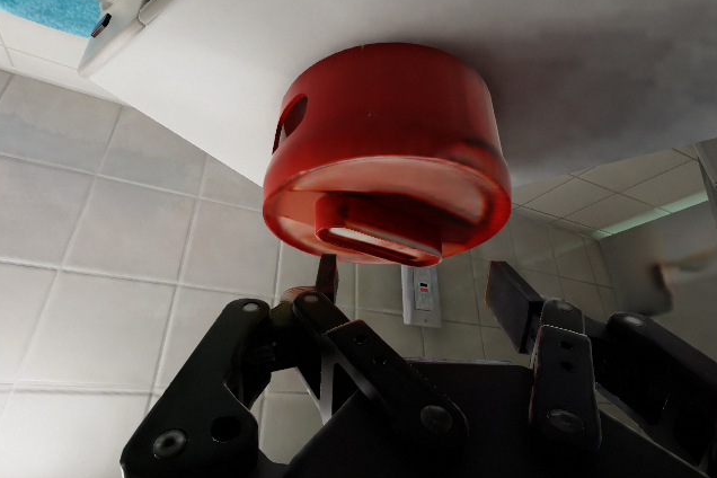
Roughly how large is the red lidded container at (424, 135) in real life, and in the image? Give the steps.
Physical span ≈ 9.7 cm
Edge pixels: (271, 154), (502, 154)
Span in pixels = 502 − 271 = 231 px
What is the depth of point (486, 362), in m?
0.098
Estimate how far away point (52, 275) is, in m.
0.364
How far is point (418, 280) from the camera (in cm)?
55.1
